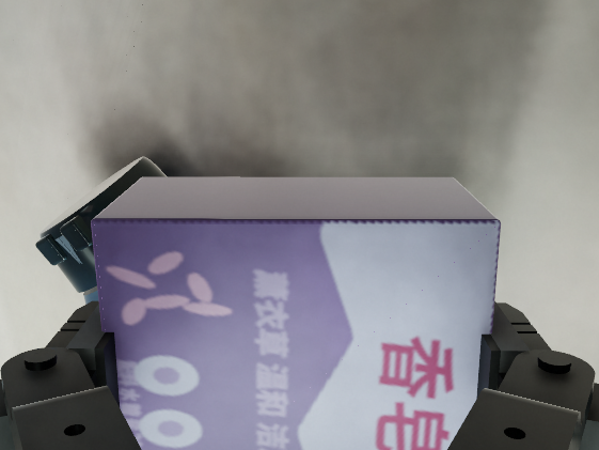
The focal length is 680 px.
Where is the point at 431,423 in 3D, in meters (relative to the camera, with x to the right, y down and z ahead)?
(0.024, 0.037, 0.126)

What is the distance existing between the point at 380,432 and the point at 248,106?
0.09m

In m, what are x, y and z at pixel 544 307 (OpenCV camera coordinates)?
(0.065, 0.022, 0.182)

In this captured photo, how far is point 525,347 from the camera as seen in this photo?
11.6cm

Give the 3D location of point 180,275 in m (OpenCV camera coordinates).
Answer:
(-0.021, 0.009, 0.119)

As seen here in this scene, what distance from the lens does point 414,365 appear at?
0.12 metres

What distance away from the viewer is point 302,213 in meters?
0.12

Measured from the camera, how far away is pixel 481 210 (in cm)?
12.3

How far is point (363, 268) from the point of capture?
0.12m

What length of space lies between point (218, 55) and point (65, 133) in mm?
63

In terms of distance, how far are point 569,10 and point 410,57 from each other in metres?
0.04

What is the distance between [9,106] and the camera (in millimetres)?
212

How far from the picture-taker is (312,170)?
0.18m

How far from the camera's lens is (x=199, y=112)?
7.40 inches

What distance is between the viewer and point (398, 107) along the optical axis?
6.56 inches
